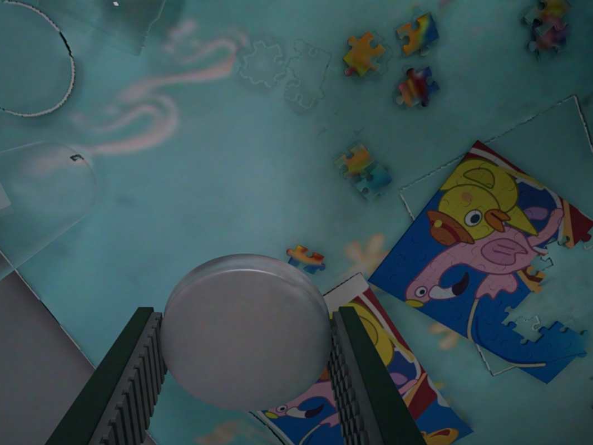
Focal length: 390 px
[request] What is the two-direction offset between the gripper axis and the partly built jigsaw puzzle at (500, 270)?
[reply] Right by 15.1cm, then down by 3.2cm
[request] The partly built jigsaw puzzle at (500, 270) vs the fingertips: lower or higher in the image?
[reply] Higher
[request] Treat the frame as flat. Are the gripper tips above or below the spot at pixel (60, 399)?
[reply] Above
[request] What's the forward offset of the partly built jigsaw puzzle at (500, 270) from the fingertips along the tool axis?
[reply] About 11.0cm
